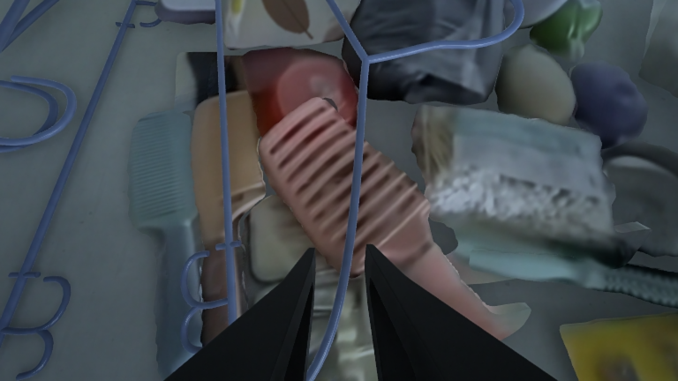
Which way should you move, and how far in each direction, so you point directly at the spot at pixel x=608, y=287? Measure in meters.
right: 0.171, down: 0.045
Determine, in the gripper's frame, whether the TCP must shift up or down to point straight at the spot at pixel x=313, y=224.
down
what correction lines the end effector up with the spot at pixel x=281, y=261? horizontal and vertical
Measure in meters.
left: 0.038, down: 0.036
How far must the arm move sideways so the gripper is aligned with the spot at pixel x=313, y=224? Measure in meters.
left: 0.016
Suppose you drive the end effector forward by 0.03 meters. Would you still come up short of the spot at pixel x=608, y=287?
No.
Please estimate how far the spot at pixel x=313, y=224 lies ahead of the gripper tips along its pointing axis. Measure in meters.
0.044
